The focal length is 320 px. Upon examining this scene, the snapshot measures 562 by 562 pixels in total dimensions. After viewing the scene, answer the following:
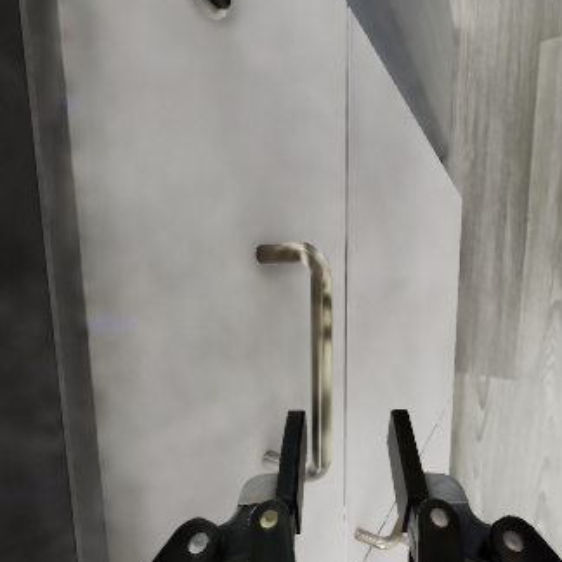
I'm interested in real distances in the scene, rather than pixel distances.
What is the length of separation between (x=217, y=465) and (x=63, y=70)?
0.451ft

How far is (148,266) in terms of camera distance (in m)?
0.116

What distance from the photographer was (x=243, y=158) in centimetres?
15.2

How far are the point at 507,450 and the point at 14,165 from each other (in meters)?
0.937

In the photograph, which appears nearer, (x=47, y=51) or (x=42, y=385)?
(x=42, y=385)

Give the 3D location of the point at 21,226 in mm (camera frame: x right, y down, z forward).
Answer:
(-54, -10, 83)

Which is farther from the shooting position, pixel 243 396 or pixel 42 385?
pixel 243 396

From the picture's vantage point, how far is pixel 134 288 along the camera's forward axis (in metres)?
0.112

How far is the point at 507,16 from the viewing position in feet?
2.319

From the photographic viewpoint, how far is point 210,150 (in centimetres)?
13.8

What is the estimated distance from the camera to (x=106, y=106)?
4.32 inches

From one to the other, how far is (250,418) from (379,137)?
24.3 centimetres

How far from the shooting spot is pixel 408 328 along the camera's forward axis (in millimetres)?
356

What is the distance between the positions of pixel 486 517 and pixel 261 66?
1.013 meters

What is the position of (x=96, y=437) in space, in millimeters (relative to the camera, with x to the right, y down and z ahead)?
(-52, 48, 100)

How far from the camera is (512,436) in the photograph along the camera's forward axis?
0.644 metres
